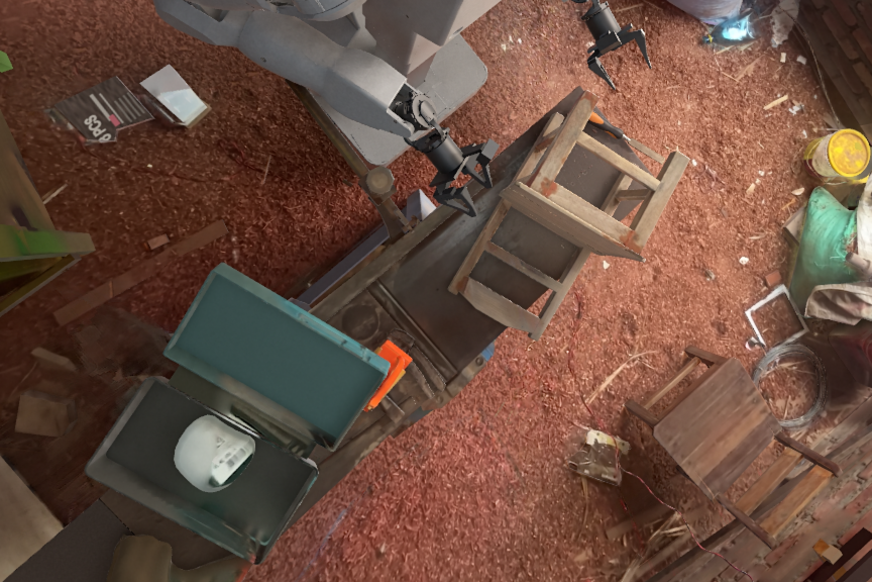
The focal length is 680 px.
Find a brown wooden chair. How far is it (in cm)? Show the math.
Pixel: (711, 449)
Opposite edges: (672, 376), (801, 513)
Apparent size = √((801 - 672)² + (513 - 376)²) = 188 px
Real size ≈ 59.1 cm
Distance from the camera = focal length × real size / apparent size = 680 × 59.1 / 188 = 213.8 cm
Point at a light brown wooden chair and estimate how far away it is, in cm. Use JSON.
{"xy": [552, 209], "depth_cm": 141.0}
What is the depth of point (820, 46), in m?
2.742
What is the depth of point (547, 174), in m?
1.387
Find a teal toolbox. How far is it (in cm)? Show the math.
Pixel: (255, 336)
Opposite edges: (171, 520), (306, 311)
Apparent size = √((306 - 171)² + (520 - 311)²) = 249 px
Real size ≈ 51.2 cm
Distance from the camera = focal length × real size / apparent size = 680 × 51.2 / 249 = 139.8 cm
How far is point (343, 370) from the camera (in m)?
1.419
